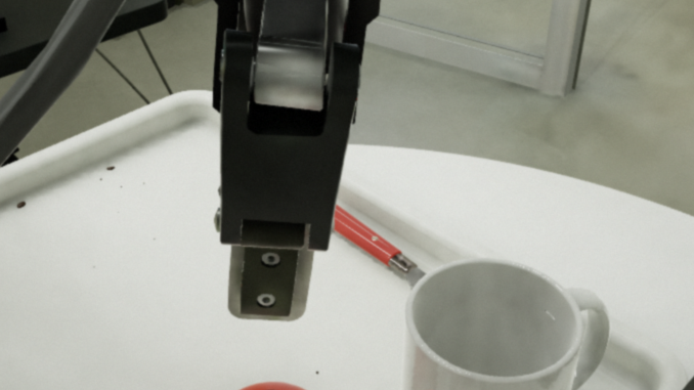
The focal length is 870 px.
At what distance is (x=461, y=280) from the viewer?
0.433m

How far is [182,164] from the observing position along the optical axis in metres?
0.666

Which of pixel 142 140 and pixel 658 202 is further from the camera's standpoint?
pixel 658 202

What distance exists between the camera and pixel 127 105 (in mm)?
2176

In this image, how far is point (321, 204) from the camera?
182 millimetres

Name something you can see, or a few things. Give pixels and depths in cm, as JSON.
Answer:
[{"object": "red-handled knife", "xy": [388, 254], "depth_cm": 56.5}]

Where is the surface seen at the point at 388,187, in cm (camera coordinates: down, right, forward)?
(-0.5, 3.1, 65.2)

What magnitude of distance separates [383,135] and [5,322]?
5.208 ft

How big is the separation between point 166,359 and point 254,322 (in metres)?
0.056

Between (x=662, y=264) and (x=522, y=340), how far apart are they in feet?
0.607

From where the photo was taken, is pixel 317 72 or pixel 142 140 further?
pixel 142 140

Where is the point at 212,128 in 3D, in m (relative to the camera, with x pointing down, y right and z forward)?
(-0.053, -0.108, 0.703)

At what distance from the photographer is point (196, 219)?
61.1cm

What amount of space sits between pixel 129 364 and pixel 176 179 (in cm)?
18.4

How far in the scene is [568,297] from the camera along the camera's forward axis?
1.333 ft

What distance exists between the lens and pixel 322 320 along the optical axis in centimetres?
53.0

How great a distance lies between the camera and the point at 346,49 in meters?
0.158

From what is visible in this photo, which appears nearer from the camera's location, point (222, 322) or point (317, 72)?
point (317, 72)
